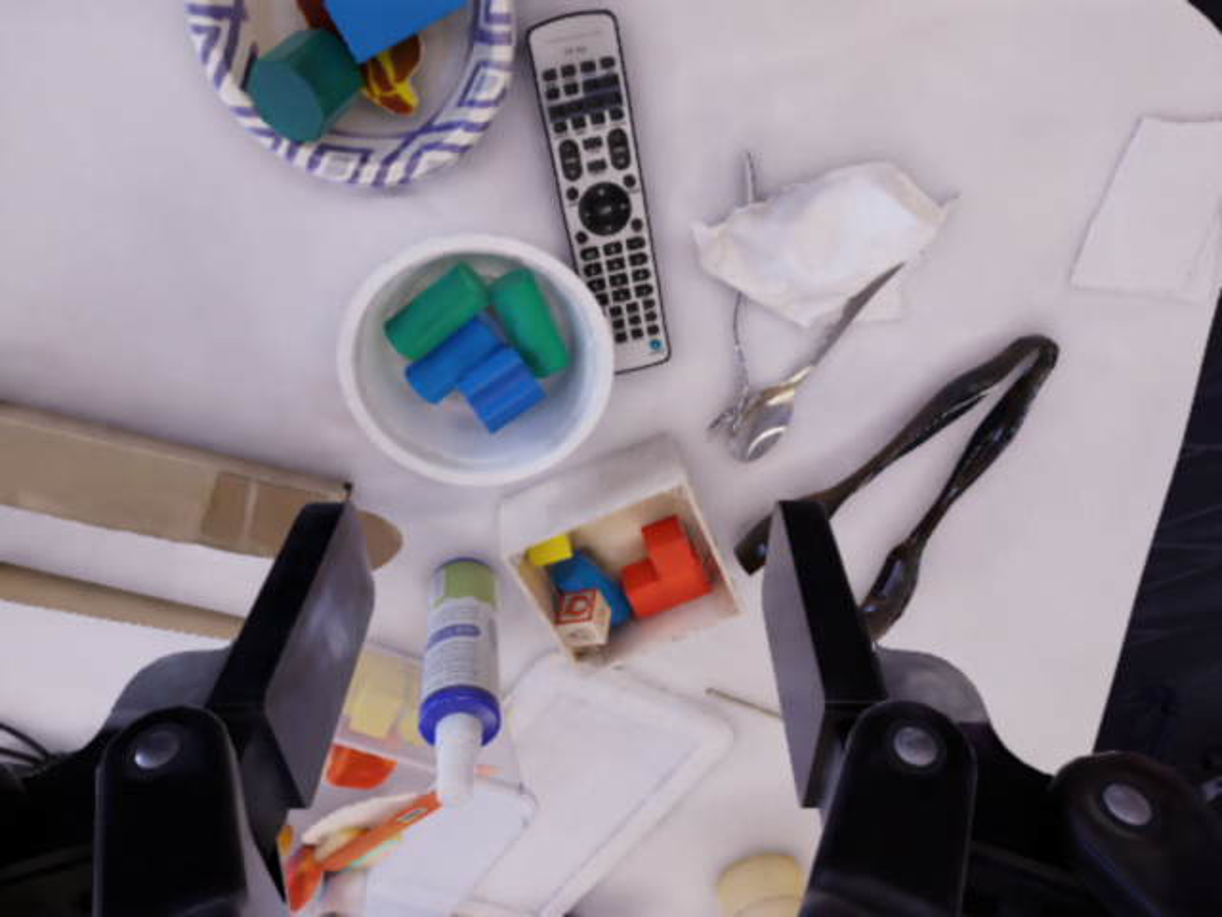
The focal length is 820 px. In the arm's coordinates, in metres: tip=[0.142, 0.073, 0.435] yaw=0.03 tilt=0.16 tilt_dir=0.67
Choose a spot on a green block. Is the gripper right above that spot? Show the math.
Green block: at (291, 71)
Spot straight below the gripper: (507, 126)
Offset right in the image ≈ -0.099 m
Offset up in the image ≈ 0.034 m
Image right, in the arm's axes = (cos(yaw), sin(yaw)) = (cos(0.03), sin(0.03)) = (1.000, 0.030)
Image up, in the arm's axes = (-sin(yaw), cos(yaw)) = (-0.030, 1.000)
Move = offset right × image right + offset up × image up = -0.099 × (1.000, 0.030) + 0.034 × (-0.030, 1.000) = (-0.100, 0.031) m
Goal = tip + move = (0.142, 0.073) + (-0.100, 0.031) = (0.042, 0.104) m
Length of the move = √((-0.100)² + 0.031²) = 0.105 m
Lined up (within 0.02 m)? 0.105 ≥ 0.02, so no
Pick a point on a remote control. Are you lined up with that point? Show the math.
Remote control: at (606, 201)
Spot straight below the gripper: (507, 126)
Offset right in the image ≈ 0.053 m
Offset up in the image ≈ -0.039 m
Image right, in the arm's axes = (cos(yaw), sin(yaw)) = (cos(0.03), sin(0.03)) = (1.000, 0.030)
Image up, in the arm's axes = (-sin(yaw), cos(yaw)) = (-0.030, 1.000)
Move = offset right × image right + offset up × image up = 0.053 × (1.000, 0.030) + (-0.039) × (-0.030, 1.000) = (0.054, -0.037) m
Goal = tip + move = (0.142, 0.073) + (0.054, -0.037) = (0.196, 0.036) m
Length of the move = √(0.054² + (-0.037)²) = 0.065 m
Lined up (within 0.02 m)? 0.065 ≥ 0.02, so no
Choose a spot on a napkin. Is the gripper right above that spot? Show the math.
Napkin: at (808, 249)
Spot straight below the gripper: (507, 126)
Offset right in the image ≈ 0.170 m
Offset up in the image ≈ -0.065 m
Image right, in the arm's axes = (cos(yaw), sin(yaw)) = (cos(0.03), sin(0.03)) = (1.000, 0.030)
Image up, in the arm's axes = (-sin(yaw), cos(yaw)) = (-0.030, 1.000)
Move = offset right × image right + offset up × image up = 0.170 × (1.000, 0.030) + (-0.065) × (-0.030, 1.000) = (0.172, -0.060) m
Goal = tip + move = (0.142, 0.073) + (0.172, -0.060) = (0.314, 0.013) m
Length of the move = √(0.172² + (-0.060)²) = 0.182 m
Lined up (within 0.02 m)? 0.182 ≥ 0.02, so no
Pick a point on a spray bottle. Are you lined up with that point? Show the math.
Spray bottle: at (474, 658)
Spot straight below the gripper: (507, 126)
Offset right in the image ≈ -0.042 m
Offset up in the image ≈ -0.299 m
Image right, in the arm's axes = (cos(yaw), sin(yaw)) = (cos(0.03), sin(0.03)) = (1.000, 0.030)
Image up, in the arm's axes = (-sin(yaw), cos(yaw)) = (-0.030, 1.000)
Move = offset right × image right + offset up × image up = -0.042 × (1.000, 0.030) + (-0.299) × (-0.030, 1.000) = (-0.033, -0.300) m
Goal = tip + move = (0.142, 0.073) + (-0.033, -0.300) = (0.109, -0.227) m
Length of the move = √((-0.033)² + (-0.300)²) = 0.302 m
Lined up (within 0.02 m)? 0.302 ≥ 0.02, so no
